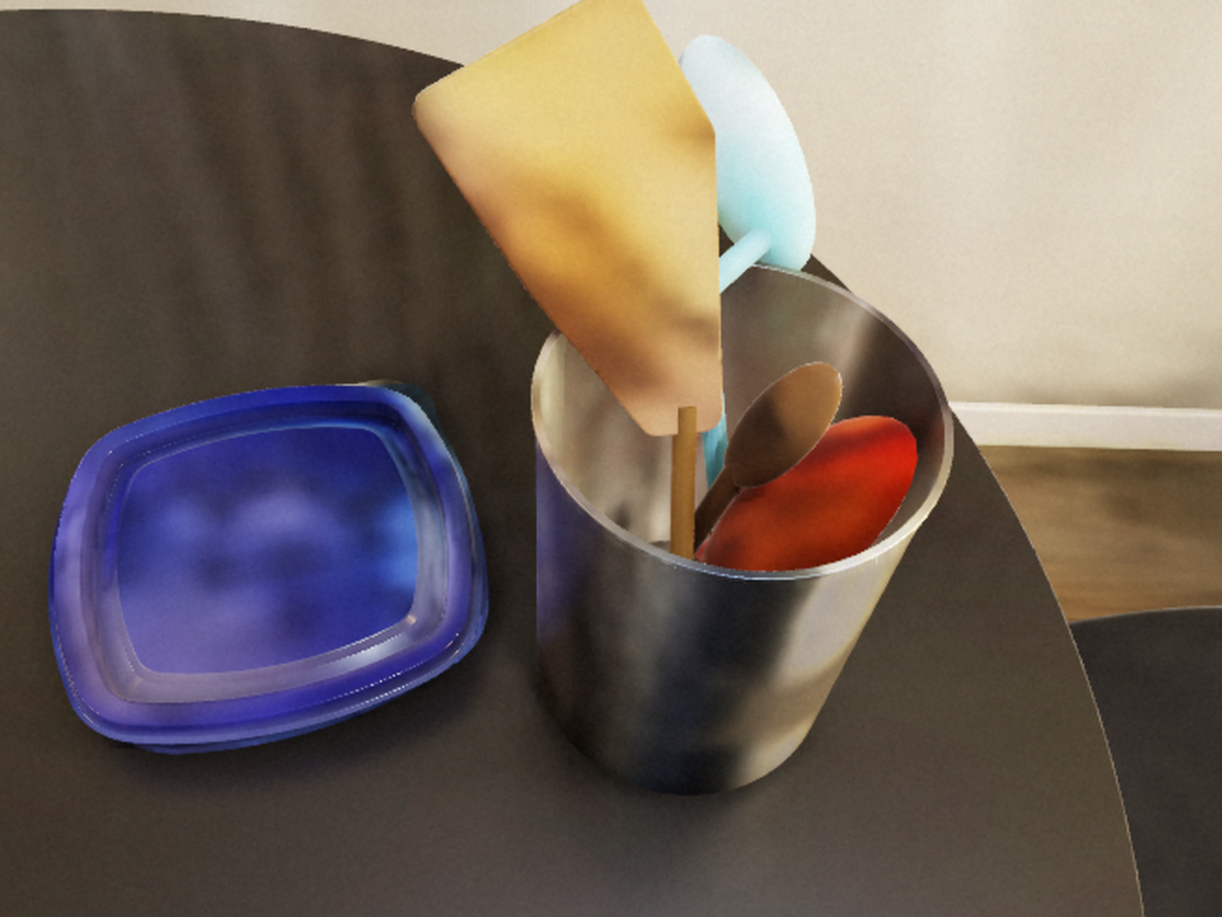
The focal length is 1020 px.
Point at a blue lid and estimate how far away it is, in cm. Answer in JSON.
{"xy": [330, 601], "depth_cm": 42.7}
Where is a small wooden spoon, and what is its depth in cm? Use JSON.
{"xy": [807, 407], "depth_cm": 29.8}
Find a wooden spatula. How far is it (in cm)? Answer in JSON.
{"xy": [597, 245], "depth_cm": 30.7}
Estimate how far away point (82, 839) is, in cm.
39.0
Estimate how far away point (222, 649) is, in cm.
41.0
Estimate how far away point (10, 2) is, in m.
0.978
